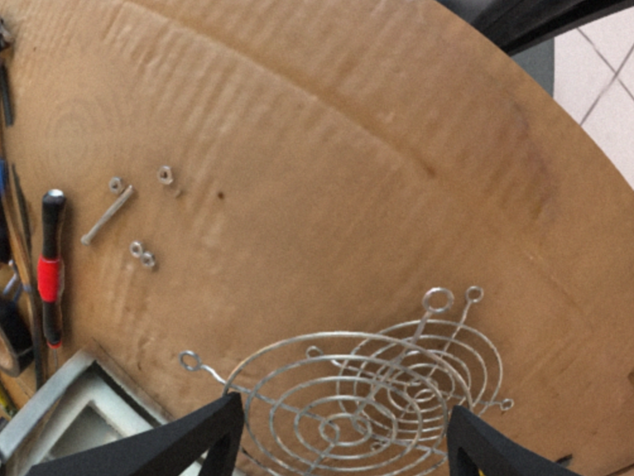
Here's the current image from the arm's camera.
Looking through the camera, the wire fan guard seen at (361, 405) is about 9.8 cm away.
The image puts the tape roll seen at (3, 315) at a depth of 16.1 cm.
From the camera's viewpoint, the farther of pixel (547, 72) and pixel (461, 436) is pixel (547, 72).
